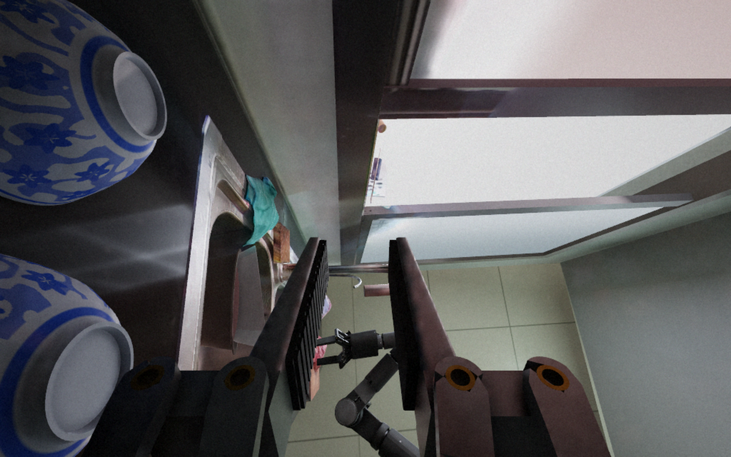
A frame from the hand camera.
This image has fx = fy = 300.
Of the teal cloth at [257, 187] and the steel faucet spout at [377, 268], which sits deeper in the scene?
The steel faucet spout sits farther back.

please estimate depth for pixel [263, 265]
About 71.1 cm from the camera.

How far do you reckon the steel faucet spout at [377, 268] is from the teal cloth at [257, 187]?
38.7 cm

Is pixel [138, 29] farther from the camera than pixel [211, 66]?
Nope

